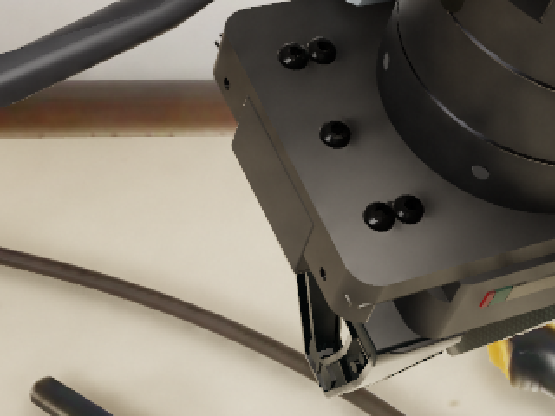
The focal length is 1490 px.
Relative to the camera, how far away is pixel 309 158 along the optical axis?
0.886ft

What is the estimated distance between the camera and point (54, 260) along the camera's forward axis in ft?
1.59

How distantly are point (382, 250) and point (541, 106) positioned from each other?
3.8 centimetres

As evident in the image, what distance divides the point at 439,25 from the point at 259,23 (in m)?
0.04

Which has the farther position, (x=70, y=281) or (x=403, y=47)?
(x=70, y=281)

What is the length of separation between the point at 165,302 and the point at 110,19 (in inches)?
12.24

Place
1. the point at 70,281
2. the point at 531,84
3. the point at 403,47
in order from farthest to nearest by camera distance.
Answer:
the point at 70,281, the point at 403,47, the point at 531,84

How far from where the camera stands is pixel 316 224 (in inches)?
10.44

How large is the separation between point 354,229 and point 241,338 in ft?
0.63

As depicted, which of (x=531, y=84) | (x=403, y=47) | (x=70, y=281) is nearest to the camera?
(x=531, y=84)

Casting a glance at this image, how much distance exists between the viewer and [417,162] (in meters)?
0.28

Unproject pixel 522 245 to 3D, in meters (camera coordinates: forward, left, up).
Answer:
(0.269, -0.044, -0.007)

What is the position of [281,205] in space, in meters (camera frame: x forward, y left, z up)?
(0.277, -0.001, 0.000)

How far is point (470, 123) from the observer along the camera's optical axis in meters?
0.26

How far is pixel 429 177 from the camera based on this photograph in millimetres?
274

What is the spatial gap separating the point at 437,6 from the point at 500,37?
0.050 feet

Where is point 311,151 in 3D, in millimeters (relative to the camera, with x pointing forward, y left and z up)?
(271, -6, 10)

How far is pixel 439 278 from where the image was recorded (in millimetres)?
265

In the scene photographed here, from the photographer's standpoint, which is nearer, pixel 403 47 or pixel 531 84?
pixel 531 84

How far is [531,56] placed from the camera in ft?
0.80

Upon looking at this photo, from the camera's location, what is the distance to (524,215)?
0.27m
